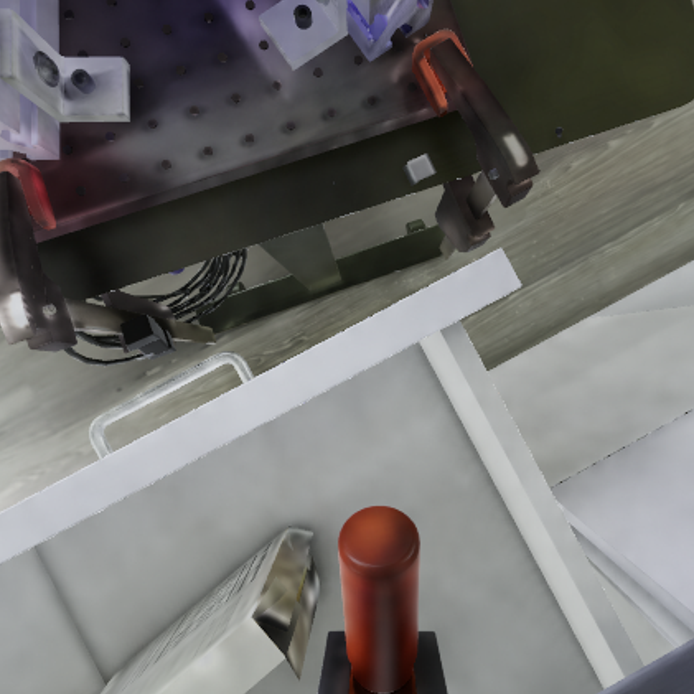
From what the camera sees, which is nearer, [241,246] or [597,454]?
[241,246]

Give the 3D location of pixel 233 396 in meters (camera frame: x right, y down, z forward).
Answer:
(-0.047, 0.021, 0.167)

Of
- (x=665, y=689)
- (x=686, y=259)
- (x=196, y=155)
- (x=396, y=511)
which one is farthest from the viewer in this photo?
(x=686, y=259)

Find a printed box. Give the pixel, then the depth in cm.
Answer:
[195, 675], 20.6 cm

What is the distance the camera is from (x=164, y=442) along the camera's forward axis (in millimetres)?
169

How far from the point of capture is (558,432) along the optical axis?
1.329ft

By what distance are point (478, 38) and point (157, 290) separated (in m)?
0.956

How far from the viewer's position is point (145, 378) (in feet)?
3.334

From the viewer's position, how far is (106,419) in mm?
254

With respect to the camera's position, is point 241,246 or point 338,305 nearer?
point 241,246

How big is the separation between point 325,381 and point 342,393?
5.31 inches

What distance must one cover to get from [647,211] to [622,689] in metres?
1.142

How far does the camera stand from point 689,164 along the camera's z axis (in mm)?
934

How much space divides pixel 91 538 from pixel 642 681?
0.346 metres

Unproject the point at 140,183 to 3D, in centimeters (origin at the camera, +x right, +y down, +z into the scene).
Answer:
(-11.9, -9.5, 23.5)

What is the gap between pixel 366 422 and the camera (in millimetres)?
297

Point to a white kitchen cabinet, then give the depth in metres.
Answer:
(553, 398), 0.505 metres

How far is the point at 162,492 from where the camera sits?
0.306 meters

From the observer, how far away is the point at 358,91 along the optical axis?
23.0cm
